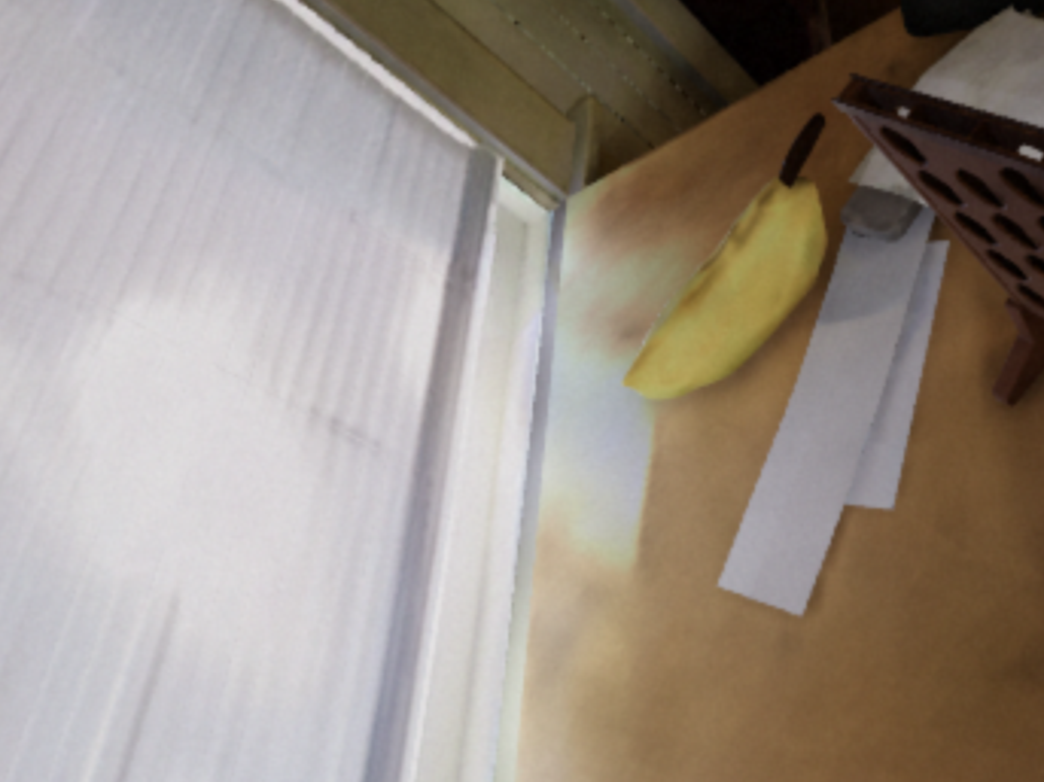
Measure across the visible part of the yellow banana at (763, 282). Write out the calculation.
Actual span ≈ 7.0 cm
Edges: (717, 246), (795, 307)
Span in the image = √((795 - 717)² + (307 - 246)²) = 99 px
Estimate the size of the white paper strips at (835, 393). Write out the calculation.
Actual span ≈ 26.1 cm
Edges: (760, 602), (890, 244)
Span in the image = √((890 - 760)² + (602 - 244)²) = 381 px
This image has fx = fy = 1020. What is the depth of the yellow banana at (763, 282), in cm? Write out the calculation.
Distance from the camera = focal length × actual span / span in the image = 1020 × 7.0 / 99 = 72.1 cm
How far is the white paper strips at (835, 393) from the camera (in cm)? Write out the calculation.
Distance from the camera = focal length × actual span / span in the image = 1020 × 26.1 / 381 = 69.9 cm
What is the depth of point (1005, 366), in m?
0.594
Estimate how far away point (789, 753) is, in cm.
59.1
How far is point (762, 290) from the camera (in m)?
0.727
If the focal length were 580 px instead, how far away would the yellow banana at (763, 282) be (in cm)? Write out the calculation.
Distance from the camera = focal length × actual span / span in the image = 580 × 7.0 / 99 = 41.0 cm
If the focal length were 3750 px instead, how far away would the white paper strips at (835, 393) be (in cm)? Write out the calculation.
Distance from the camera = focal length × actual span / span in the image = 3750 × 26.1 / 381 = 256.9 cm
